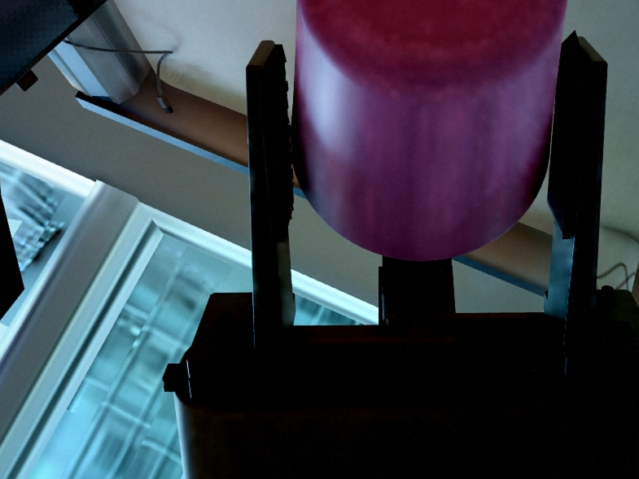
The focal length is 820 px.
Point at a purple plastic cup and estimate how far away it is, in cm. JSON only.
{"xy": [416, 163], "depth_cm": 17.9}
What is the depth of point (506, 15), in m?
0.155
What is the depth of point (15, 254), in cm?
9.0
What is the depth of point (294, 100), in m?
0.208
